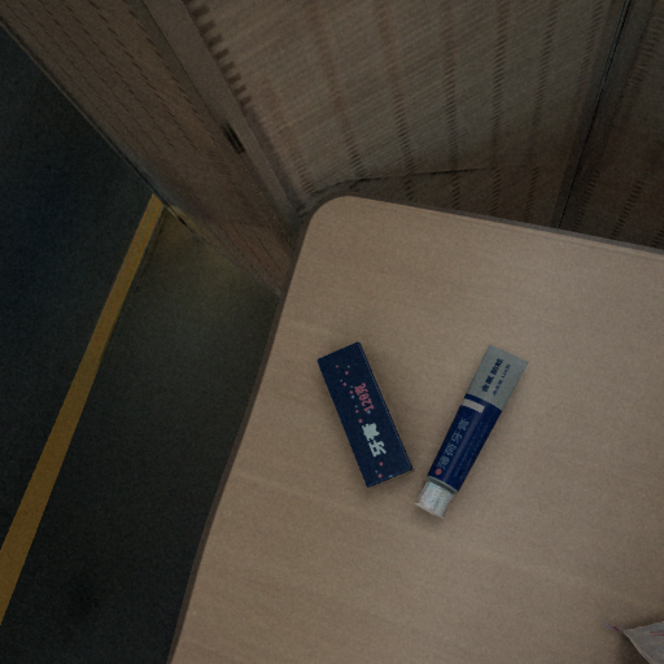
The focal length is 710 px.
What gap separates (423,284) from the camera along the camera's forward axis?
0.791 metres

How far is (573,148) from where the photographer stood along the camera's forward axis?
1.127m

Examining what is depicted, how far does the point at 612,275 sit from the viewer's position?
0.756 metres

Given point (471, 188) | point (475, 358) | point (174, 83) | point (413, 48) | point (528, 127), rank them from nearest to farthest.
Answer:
point (174, 83) < point (413, 48) < point (475, 358) < point (528, 127) < point (471, 188)

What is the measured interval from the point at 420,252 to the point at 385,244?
0.135 ft

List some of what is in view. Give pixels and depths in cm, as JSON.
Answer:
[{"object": "dark blue toothpaste box", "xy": [355, 402], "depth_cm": 72.9}]

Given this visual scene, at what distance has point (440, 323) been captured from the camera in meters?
0.777

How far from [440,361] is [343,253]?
0.168 metres

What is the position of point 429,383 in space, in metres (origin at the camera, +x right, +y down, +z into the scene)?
(0.105, 0.055, 0.763)

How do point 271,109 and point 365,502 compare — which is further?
point 365,502

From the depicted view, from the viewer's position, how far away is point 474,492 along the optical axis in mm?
727

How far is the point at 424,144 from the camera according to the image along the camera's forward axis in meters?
0.886

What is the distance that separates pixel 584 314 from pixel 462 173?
340 millimetres

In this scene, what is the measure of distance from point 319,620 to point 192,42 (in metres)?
0.554

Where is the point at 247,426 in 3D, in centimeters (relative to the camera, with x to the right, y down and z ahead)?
(-9.4, 10.4, 78.8)

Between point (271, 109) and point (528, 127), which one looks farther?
point (528, 127)

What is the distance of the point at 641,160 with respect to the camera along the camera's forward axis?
1.097 m

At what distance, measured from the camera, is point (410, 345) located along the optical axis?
30.58 inches
